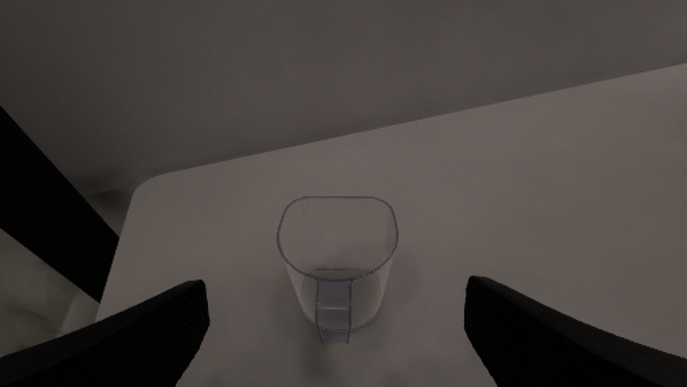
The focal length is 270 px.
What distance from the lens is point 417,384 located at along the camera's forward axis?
16.5 centimetres

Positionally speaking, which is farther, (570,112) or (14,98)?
(570,112)

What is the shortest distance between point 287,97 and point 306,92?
0.024 metres

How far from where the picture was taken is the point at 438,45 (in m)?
0.364

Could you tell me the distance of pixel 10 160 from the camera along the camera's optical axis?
0.860 feet

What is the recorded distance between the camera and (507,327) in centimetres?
8.1

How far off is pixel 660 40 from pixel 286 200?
31.87 inches

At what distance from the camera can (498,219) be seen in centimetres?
26.5

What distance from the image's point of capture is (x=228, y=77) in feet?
0.964

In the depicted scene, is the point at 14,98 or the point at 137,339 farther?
the point at 14,98

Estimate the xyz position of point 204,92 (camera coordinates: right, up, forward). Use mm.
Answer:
(-152, 111, 294)

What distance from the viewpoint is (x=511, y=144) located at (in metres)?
0.366

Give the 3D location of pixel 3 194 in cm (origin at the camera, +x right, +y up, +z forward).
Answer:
(-35.0, -0.1, 27.7)

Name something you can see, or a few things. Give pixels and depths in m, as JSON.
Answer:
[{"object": "clear container", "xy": [340, 296], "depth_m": 0.127}]

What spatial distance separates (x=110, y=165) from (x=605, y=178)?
22.24 inches

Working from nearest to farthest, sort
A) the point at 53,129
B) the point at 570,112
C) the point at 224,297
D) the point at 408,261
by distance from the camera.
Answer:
the point at 224,297
the point at 408,261
the point at 53,129
the point at 570,112

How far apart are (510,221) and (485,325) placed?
8.19 inches

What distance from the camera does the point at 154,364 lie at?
77 mm
